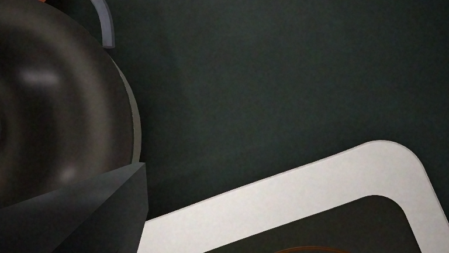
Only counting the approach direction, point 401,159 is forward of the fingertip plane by 10.8 cm.
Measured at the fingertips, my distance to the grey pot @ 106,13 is 14.8 cm.
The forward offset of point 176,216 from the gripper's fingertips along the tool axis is 9.8 cm.
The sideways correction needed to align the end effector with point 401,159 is 6.3 cm to the right.
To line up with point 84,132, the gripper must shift left.
